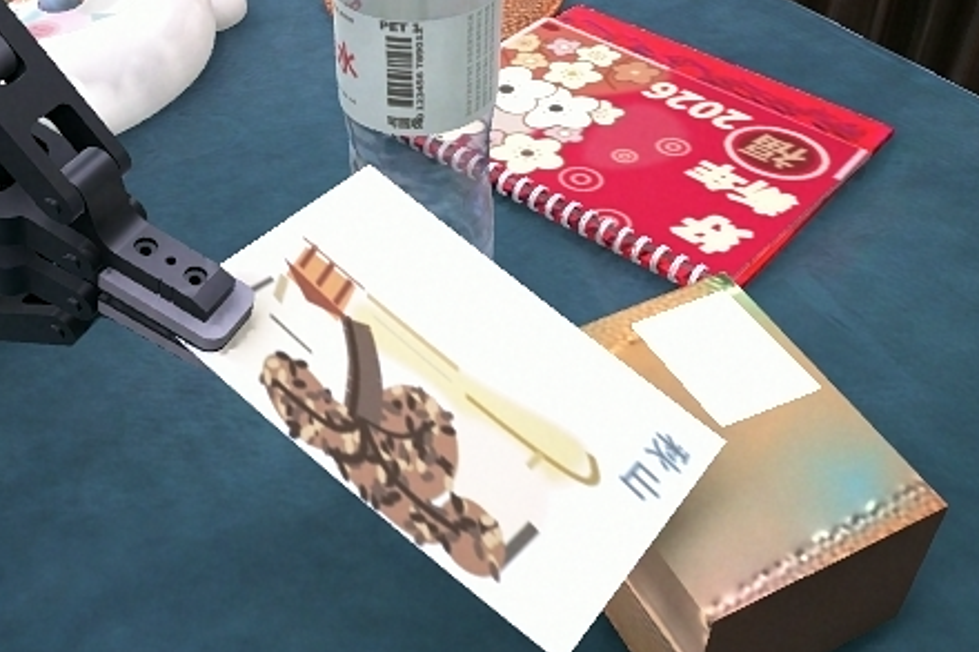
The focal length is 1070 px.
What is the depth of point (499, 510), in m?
0.28
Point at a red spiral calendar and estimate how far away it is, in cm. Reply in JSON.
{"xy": [684, 154], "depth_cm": 54.2}
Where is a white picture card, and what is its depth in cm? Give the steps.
Position in the image: (517, 506)
Edge pixels: (249, 246), (642, 552)
Apparent span = sqrt((642 - 249)^2 + (552 - 246)^2) = 498 px
True span: about 14.0 cm
Distance from the camera = focal length * true span / apparent span = 1070 * 14.0 / 498 = 30.1 cm
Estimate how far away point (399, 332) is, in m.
0.31
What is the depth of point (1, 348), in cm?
46.1
